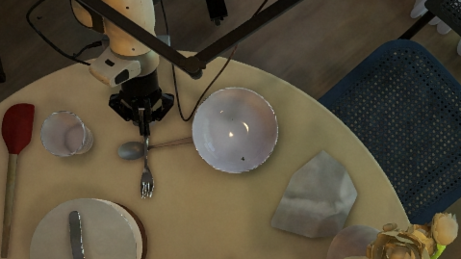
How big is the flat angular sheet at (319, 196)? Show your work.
True size ≈ 17.2 cm
Edges: (302, 234), (336, 160)
Size in the image = √((336 − 302)² + (234 − 160)²) = 81 px
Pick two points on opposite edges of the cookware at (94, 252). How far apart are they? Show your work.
True size ≈ 20.3 cm
Edges: (28, 252), (136, 252)
Size in the image = 136 − 28 = 108 px
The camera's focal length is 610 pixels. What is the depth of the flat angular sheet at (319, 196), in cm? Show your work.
Distance = focal length × true size ÷ size in the image = 610 × 17.2 ÷ 81 = 129.5 cm
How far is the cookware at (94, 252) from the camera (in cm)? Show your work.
Distance = focal length × true size ÷ size in the image = 610 × 20.3 ÷ 108 = 114.7 cm
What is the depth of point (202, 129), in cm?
128.5
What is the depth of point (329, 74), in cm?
211.7
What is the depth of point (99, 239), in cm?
115.4
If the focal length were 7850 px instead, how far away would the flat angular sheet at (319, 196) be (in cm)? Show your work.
Distance = focal length × true size ÷ size in the image = 7850 × 17.2 ÷ 81 = 1666.9 cm
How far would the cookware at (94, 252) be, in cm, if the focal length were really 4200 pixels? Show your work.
Distance = focal length × true size ÷ size in the image = 4200 × 20.3 ÷ 108 = 789.4 cm
